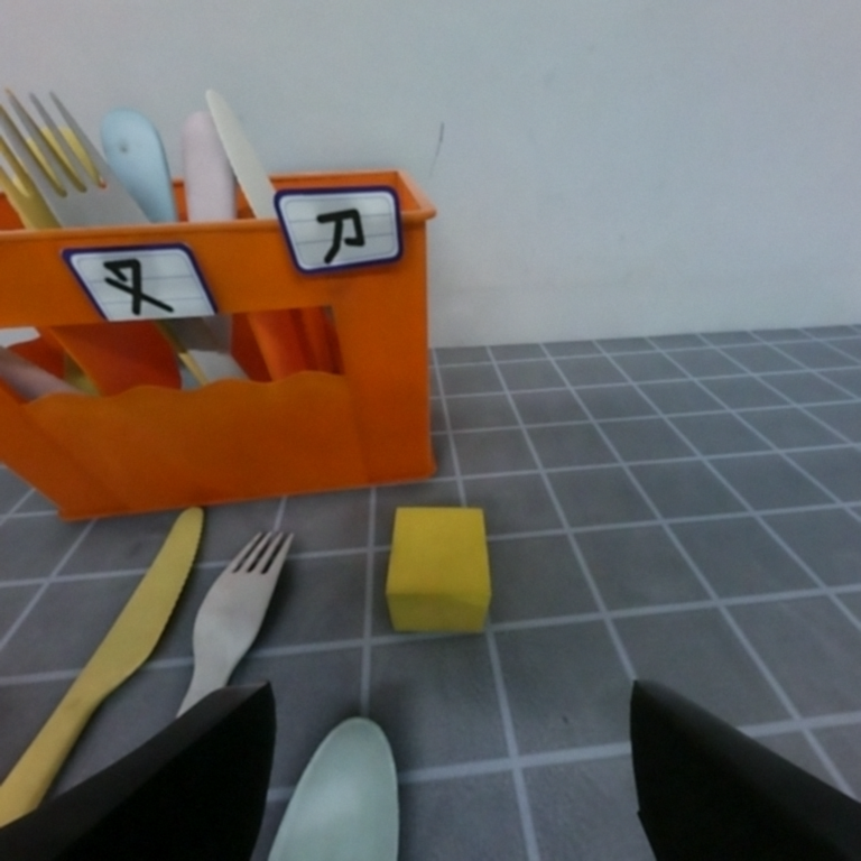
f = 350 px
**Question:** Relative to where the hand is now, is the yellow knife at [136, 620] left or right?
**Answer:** Left, that's it.

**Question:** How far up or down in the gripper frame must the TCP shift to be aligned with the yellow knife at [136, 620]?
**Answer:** The up/down offset of the yellow knife at [136, 620] from the tool axis, in gripper coordinates, is 20 millimeters down.

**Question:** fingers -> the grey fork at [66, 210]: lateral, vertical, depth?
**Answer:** The grey fork at [66, 210] is 127 millimeters to the left, 129 millimeters up and 51 millimeters forward.

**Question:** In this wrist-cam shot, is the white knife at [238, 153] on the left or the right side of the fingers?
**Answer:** That's left.

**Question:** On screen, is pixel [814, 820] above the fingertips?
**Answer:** No.

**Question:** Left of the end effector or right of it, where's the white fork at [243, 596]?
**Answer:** My answer: left.

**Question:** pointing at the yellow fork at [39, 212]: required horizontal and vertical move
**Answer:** 133 millimeters to the left and 126 millimeters up in the gripper frame.

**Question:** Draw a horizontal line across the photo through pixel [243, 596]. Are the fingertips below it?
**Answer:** Yes.

